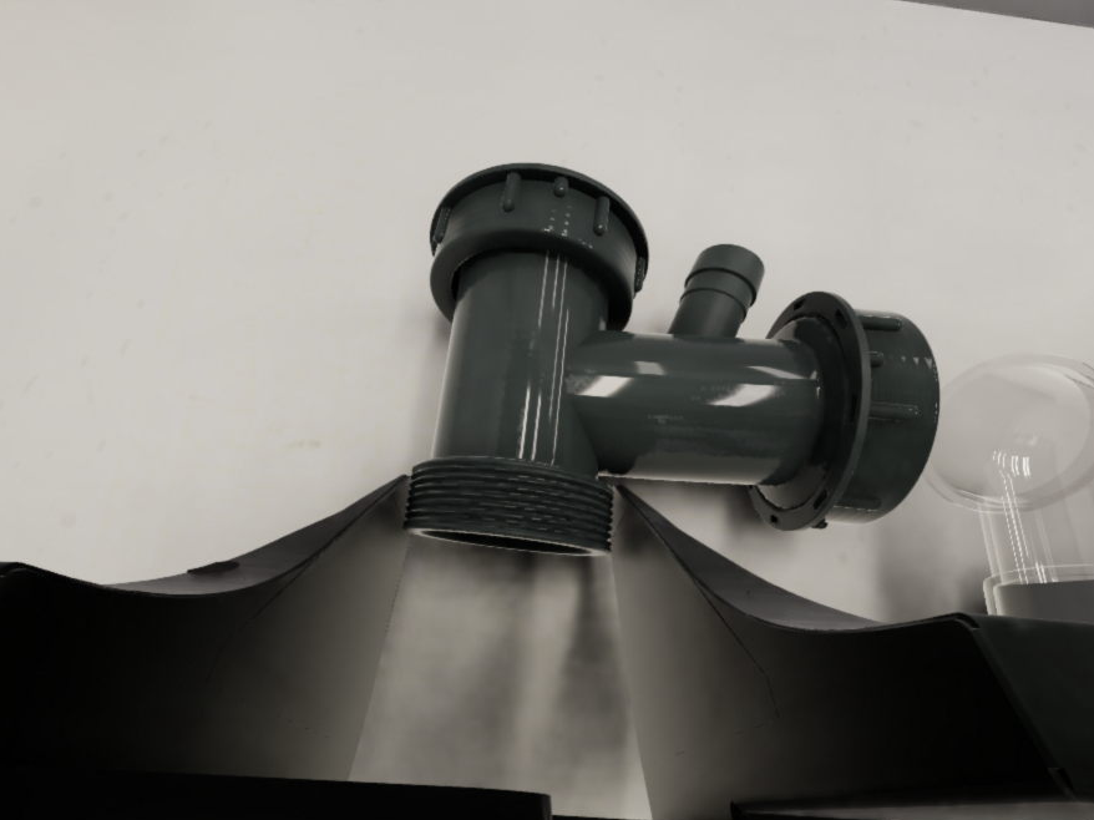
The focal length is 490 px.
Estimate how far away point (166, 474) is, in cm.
17.0
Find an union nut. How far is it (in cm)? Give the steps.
Location: (876, 479)
Edge pixels: (833, 523), (860, 309)
Span in the image = sqrt((860 - 833)^2 + (523 - 309)^2) = 216 px
True span ≈ 5.6 cm
Depth = focal length * true span / span in the image = 490 * 5.6 / 216 = 12.7 cm
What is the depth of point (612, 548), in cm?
14.3
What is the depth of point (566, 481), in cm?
11.6
